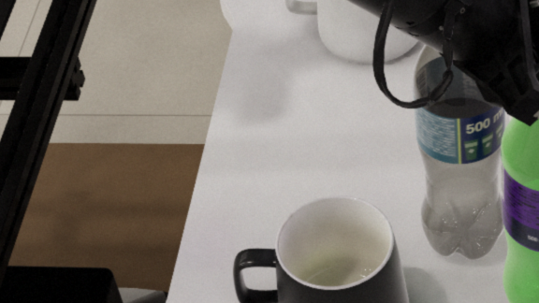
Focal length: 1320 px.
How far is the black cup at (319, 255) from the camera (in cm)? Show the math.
True size ≈ 11.3 cm
Edge pixels: (236, 255), (399, 255)
Apparent size = 399 - 236 = 163 px
Depth = focal length × true size / apparent size = 1320 × 11.3 / 163 = 91.5 cm
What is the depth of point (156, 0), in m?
2.332
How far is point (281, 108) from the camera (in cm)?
111.7
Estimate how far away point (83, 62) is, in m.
2.235
